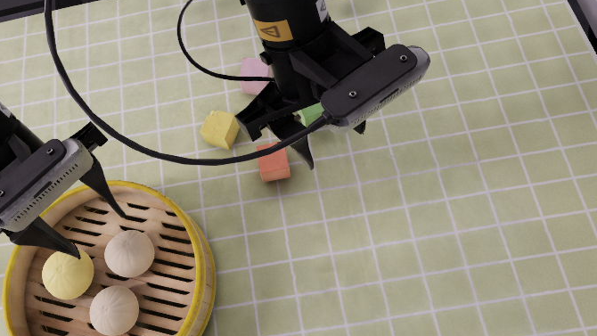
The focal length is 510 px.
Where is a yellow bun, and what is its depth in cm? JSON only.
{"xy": [72, 273], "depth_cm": 54.5}
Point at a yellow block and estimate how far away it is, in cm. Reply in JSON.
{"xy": [218, 132], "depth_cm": 61.5}
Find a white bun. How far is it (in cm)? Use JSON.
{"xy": [123, 254], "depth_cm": 54.1}
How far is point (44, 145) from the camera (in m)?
0.40
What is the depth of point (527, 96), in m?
0.62
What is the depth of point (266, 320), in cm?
56.2
